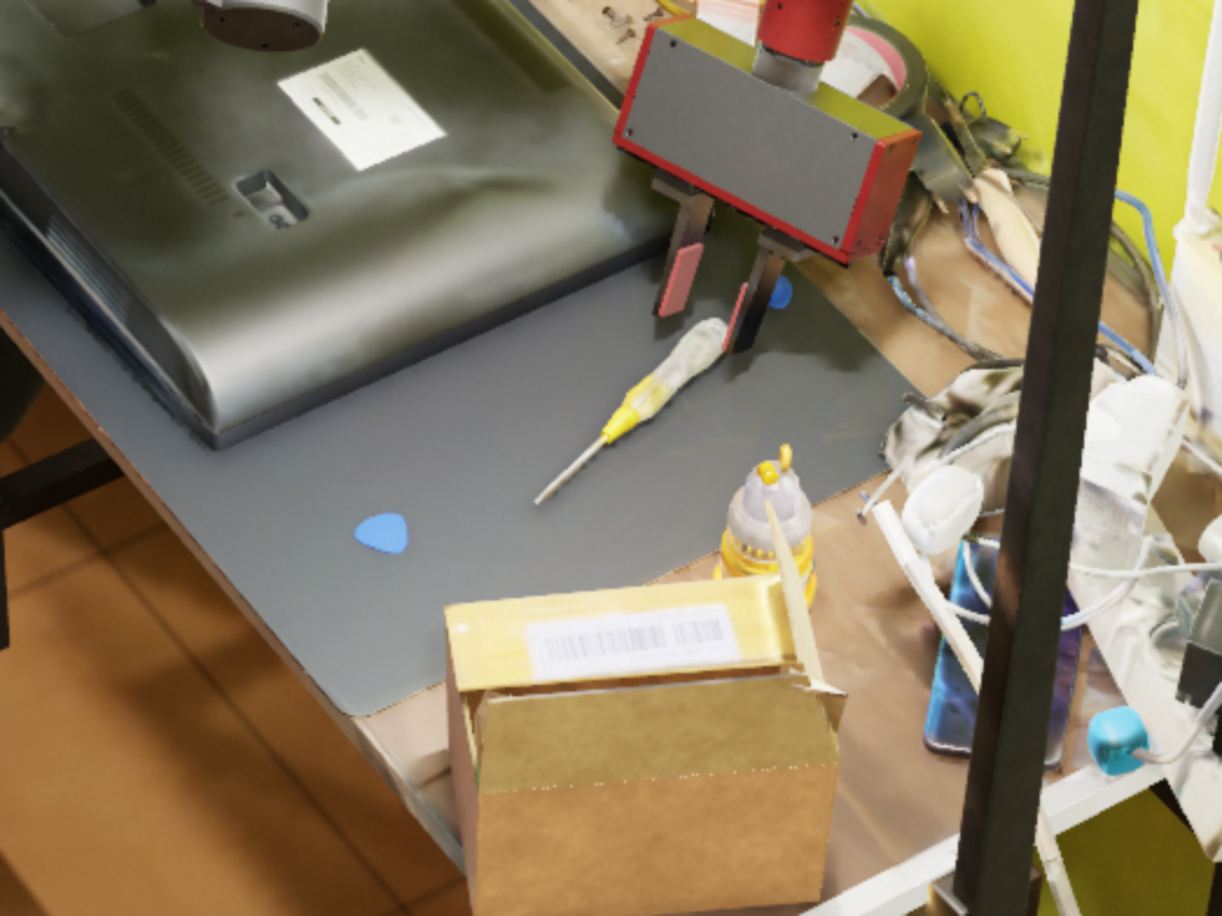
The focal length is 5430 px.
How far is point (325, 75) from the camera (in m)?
3.144
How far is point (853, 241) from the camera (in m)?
2.964
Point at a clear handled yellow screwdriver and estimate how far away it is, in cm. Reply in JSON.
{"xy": [702, 351], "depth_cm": 304.3}
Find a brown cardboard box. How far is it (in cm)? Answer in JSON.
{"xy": [643, 805], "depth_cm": 271.6}
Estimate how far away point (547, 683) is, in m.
2.733
